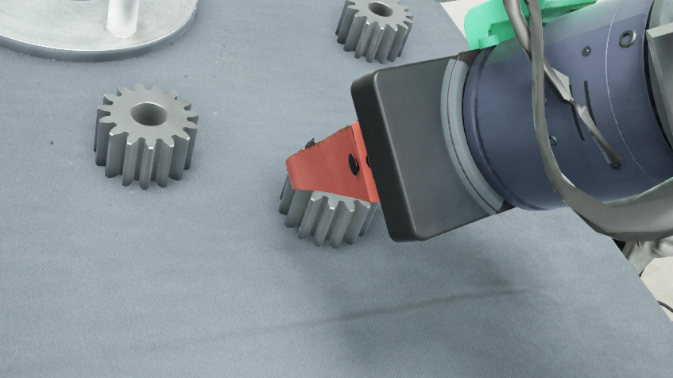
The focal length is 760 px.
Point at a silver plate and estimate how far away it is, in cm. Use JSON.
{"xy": [139, 19], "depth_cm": 40.5}
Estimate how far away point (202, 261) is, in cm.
30.9
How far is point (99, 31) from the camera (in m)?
0.39
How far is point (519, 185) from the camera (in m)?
0.22
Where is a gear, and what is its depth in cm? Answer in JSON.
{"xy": [386, 32], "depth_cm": 44.4}
